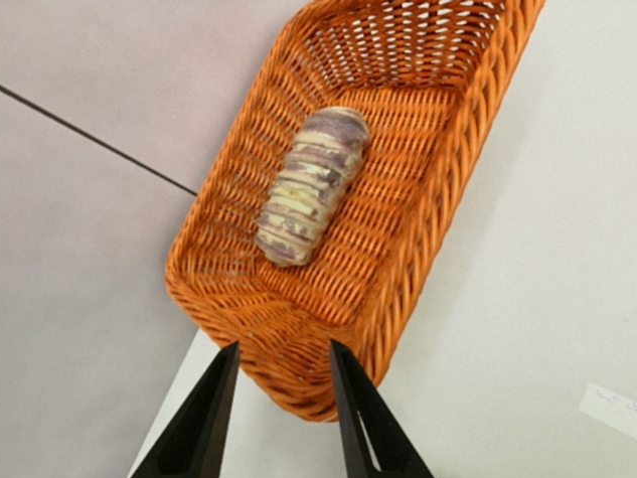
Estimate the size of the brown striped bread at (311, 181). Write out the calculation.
Physical size ≈ 15.0 cm
Endpoints: (272, 261), (349, 107)
Size in pixels = sqrt((349 - 272)^2 + (261 - 107)^2) = 172 px
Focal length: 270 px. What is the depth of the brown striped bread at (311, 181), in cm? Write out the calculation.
Depth = focal length * physical size / size in pixels = 270 * 15.0 / 172 = 23.5 cm
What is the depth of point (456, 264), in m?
0.193
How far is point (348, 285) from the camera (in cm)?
22.0
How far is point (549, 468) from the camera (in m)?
0.142
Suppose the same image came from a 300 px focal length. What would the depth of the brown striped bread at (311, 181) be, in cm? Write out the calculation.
Depth = focal length * physical size / size in pixels = 300 * 15.0 / 172 = 26.2 cm
